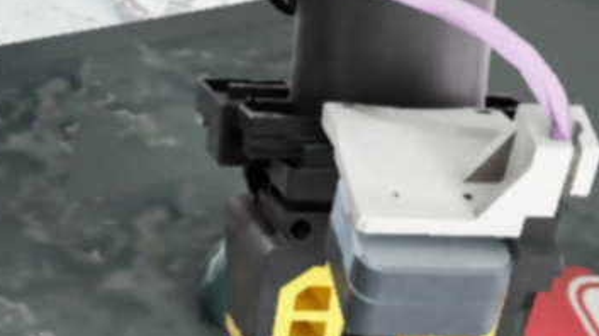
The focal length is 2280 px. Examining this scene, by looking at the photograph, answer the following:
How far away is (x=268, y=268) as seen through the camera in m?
0.641

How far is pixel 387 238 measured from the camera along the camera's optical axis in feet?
1.916

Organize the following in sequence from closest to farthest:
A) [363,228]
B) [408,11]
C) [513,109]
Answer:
[363,228]
[408,11]
[513,109]

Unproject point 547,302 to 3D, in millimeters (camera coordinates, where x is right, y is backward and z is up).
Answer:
(88, -811, -48)

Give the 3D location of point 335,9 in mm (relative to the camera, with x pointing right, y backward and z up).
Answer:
(10, -641, 44)

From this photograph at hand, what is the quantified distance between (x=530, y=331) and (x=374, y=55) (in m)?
0.193

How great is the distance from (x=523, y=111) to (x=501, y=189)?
0.021 meters

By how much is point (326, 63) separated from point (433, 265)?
9.0 centimetres

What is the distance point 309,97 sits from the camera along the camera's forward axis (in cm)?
65.1

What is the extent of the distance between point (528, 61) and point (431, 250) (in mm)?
58

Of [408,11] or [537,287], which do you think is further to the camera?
[408,11]

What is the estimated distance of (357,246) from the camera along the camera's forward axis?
1.904 feet

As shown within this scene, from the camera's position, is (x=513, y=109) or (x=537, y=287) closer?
(x=537, y=287)

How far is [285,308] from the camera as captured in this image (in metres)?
0.651

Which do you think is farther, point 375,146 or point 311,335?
point 311,335

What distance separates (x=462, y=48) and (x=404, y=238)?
3.15 inches

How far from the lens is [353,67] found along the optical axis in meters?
0.640

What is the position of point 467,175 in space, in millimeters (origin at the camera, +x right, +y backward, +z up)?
(44, -595, -2)

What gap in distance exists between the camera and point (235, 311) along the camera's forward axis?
681mm

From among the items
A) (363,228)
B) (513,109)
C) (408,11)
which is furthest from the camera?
(513,109)

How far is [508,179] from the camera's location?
22.86 inches

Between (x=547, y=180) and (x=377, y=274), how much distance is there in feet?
0.162

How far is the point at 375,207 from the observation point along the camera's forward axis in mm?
581
